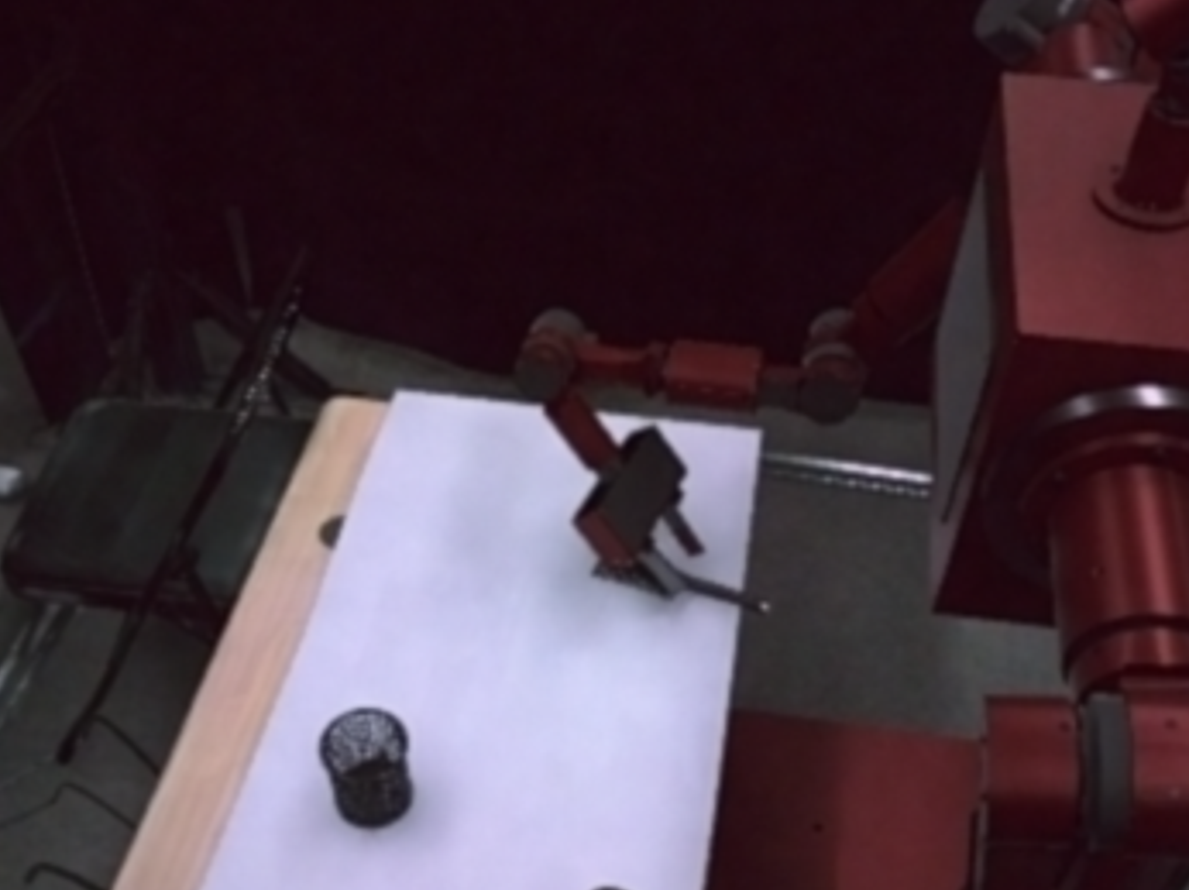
width of the black mesh cup = 0.08m.
max dimension of the black mesh cup = 0.12m.
greater camera distance (the black mesh cup, the folding chair) = The folding chair.
